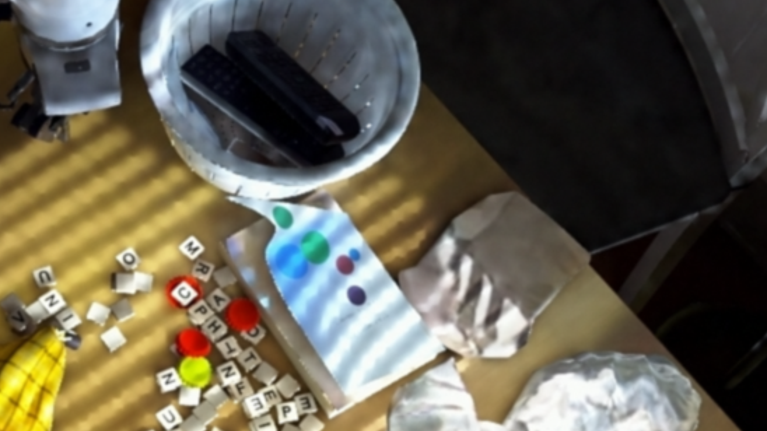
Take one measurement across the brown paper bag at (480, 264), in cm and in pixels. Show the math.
Real size ~ 12.3 cm
Edges: (445, 229), (534, 318)
Apparent size = sqrt((534 - 445)**2 + (318 - 229)**2) = 126 px
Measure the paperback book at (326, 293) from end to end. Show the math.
Real size ~ 21.2 cm
Edges: (263, 200), (388, 384)
Apparent size = sqrt((388 - 263)**2 + (384 - 200)**2) = 222 px
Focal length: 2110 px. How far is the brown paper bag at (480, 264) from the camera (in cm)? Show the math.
Depth = focal length * real size / apparent size = 2110 * 12.3 / 126 = 206.0 cm
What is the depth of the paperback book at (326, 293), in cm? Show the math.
Depth = focal length * real size / apparent size = 2110 * 21.2 / 222 = 201.5 cm
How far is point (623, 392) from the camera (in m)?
2.013
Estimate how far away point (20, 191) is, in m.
2.030
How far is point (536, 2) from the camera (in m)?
2.551
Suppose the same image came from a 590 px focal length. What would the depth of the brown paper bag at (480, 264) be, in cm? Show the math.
Depth = focal length * real size / apparent size = 590 * 12.3 / 126 = 57.6 cm
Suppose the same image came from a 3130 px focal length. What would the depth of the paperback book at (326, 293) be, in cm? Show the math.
Depth = focal length * real size / apparent size = 3130 * 21.2 / 222 = 298.9 cm
